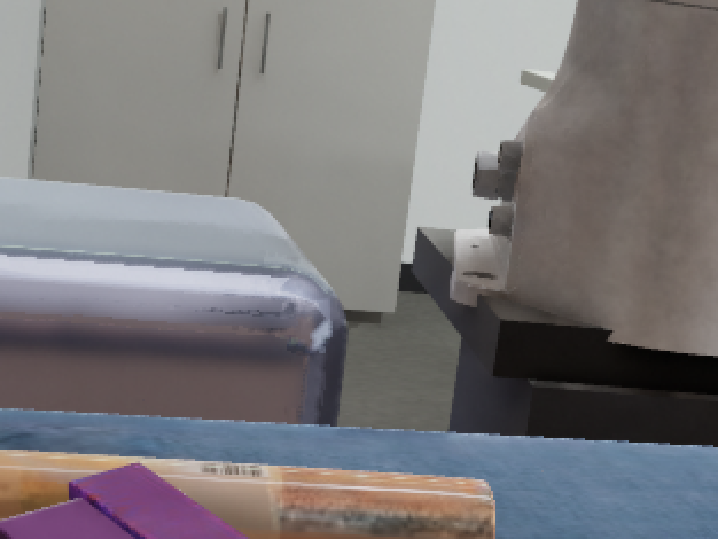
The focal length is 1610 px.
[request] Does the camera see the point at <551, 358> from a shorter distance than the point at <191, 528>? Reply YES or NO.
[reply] NO
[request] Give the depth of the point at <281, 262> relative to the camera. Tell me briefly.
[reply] Somewhere near 67.7 cm.
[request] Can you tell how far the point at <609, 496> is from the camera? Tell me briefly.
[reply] About 52.0 cm.
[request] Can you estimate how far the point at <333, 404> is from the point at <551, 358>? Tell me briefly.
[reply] I get 9.3 cm.
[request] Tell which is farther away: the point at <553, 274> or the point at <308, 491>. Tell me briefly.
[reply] Probably the point at <553, 274>.
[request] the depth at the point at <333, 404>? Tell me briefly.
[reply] 67.4 cm from the camera.
